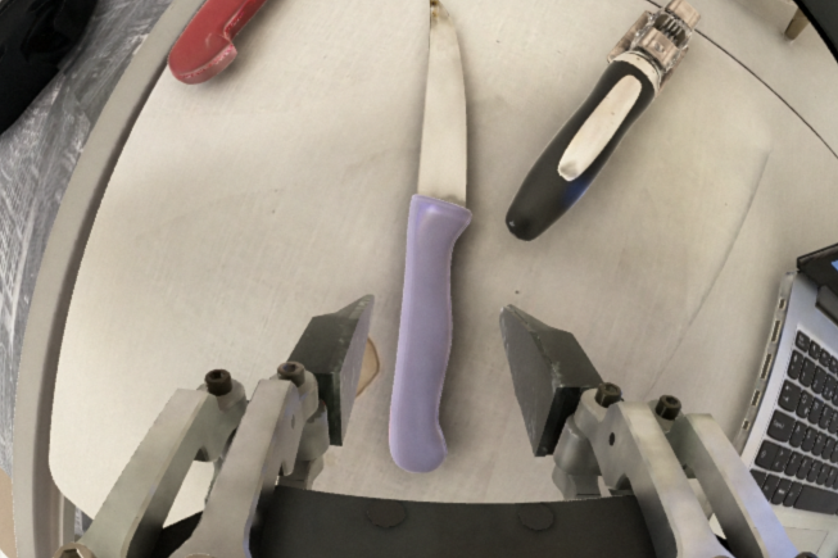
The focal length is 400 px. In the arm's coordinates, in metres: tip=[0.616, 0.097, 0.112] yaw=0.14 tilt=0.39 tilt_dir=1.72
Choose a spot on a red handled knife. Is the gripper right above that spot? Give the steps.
Red handled knife: pixel (217, 25)
Going straight down, the gripper lands at: (435, 306)
Error right in the picture ≈ -0.117 m
Error up in the picture ≈ 0.135 m
Picture right, in the arm's axes = (cos(yaw), sin(yaw)) = (cos(0.14), sin(0.14)) = (0.990, 0.140)
Picture up, in the arm's axes = (-sin(yaw), cos(yaw)) = (-0.140, 0.990)
Move = error right × picture right + error up × picture up = -0.117 × (0.990, 0.140) + 0.135 × (-0.140, 0.990) = (-0.135, 0.117) m
New position = tip + move = (0.616, 0.097) + (-0.135, 0.117) = (0.481, 0.214) m
Distance to move = √((-0.135)² + 0.117²) = 0.179 m
Lined up (within 0.02 m)? 0.179 ≥ 0.02, so no
